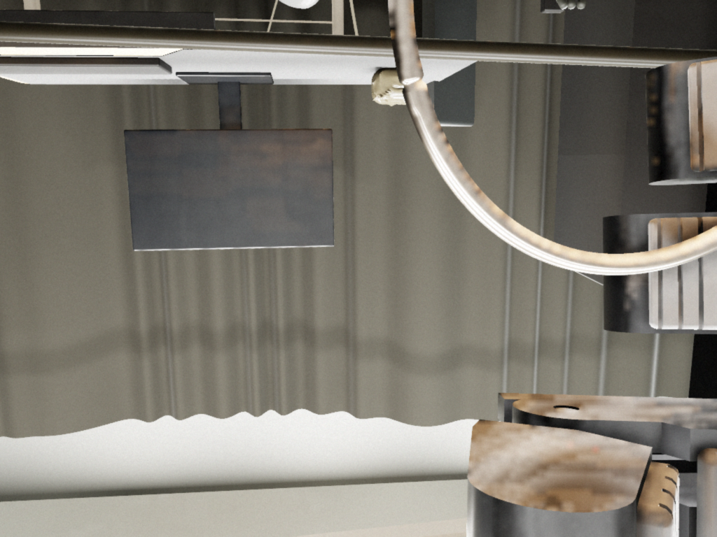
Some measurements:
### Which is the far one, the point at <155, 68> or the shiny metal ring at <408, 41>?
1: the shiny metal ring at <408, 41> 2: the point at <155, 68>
2

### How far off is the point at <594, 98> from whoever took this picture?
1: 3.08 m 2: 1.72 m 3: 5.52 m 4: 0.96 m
2

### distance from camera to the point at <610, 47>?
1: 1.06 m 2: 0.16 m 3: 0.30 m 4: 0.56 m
1

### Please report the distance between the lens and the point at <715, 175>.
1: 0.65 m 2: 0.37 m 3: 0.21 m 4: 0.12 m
4

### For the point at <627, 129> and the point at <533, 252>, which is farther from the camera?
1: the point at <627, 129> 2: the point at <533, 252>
1

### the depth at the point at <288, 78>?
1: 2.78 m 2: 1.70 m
2

